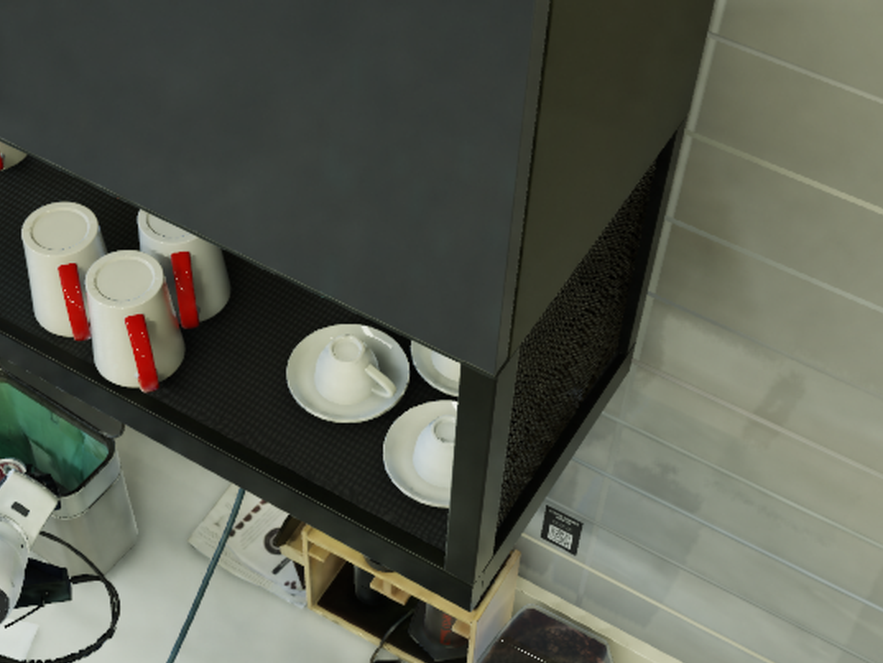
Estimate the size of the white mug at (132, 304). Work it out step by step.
Actual span ≈ 13.5 cm
Endpoints: (126, 250), (144, 391)
Span in the image = √((144 − 126)² + (391 − 250)²) = 142 px
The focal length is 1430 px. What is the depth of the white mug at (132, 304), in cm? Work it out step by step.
Depth = focal length × actual span ÷ span in the image = 1430 × 13.5 ÷ 142 = 136.0 cm
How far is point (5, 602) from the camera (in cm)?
150.0
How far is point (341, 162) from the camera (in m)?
0.957
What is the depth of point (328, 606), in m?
1.981
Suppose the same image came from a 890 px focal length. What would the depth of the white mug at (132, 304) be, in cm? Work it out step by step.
Depth = focal length × actual span ÷ span in the image = 890 × 13.5 ÷ 142 = 84.6 cm
